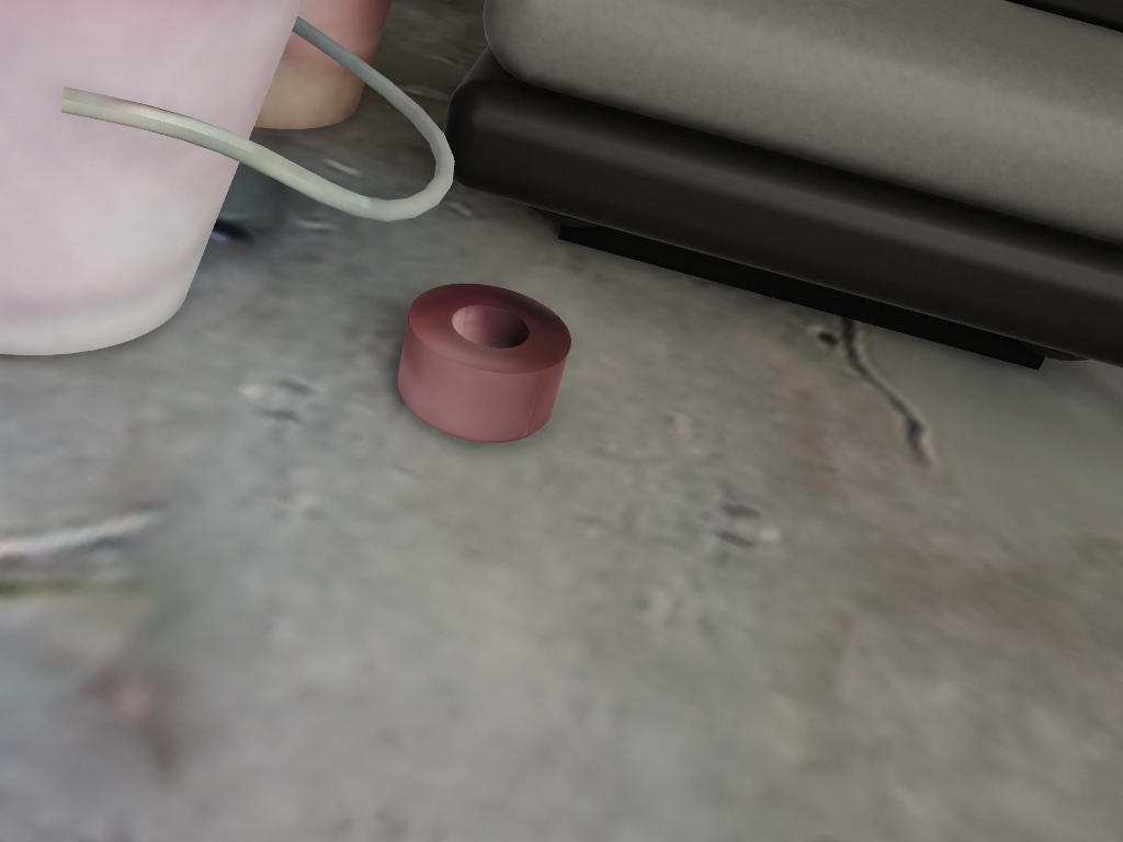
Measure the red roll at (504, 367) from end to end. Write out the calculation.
Actual span: about 8.1 cm
Opposite edges: (402, 347), (561, 379)
Span in pixels = sqrt((561 - 402)^2 + (379 - 347)^2) = 162 px
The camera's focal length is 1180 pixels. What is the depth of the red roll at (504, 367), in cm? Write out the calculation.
Depth = focal length * actual span / span in pixels = 1180 * 8.1 / 162 = 59.0 cm
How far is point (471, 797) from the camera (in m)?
0.423
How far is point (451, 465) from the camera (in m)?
0.575
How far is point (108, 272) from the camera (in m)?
0.557
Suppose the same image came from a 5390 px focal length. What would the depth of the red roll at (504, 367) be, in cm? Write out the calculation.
Depth = focal length * actual span / span in pixels = 5390 * 8.1 / 162 = 269.5 cm
